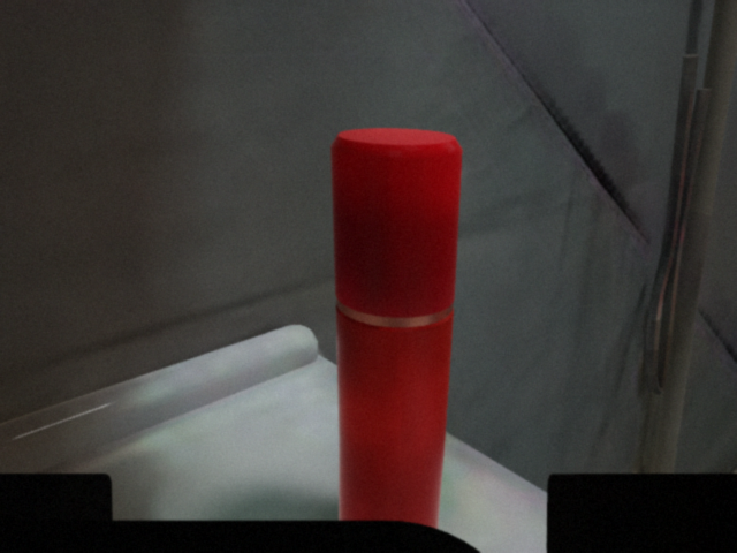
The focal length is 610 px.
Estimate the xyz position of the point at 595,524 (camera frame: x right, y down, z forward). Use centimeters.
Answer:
(2.9, 3.2, 7.9)

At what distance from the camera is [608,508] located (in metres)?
0.07

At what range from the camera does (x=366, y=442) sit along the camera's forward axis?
0.18 metres

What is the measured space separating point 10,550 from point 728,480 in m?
0.05

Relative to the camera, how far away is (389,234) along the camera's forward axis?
158 mm

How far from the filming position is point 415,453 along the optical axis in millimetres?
183

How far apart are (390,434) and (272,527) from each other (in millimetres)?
160

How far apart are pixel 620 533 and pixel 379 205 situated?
10.0 cm

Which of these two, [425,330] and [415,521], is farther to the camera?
[415,521]

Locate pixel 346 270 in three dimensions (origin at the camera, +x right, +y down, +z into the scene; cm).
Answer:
(-0.6, -0.2, 16.8)

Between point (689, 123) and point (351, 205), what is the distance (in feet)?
1.53

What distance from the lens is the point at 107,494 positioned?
3.86 inches

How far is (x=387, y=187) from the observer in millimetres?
153

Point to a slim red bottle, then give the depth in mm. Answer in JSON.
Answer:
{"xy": [384, 467], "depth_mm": 184}

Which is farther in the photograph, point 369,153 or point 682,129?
point 682,129

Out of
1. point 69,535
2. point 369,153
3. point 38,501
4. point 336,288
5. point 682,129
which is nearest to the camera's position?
point 69,535

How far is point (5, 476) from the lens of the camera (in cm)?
7.2

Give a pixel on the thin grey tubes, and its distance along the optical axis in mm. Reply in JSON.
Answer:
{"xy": [656, 371], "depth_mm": 641}

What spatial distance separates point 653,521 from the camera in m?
0.07
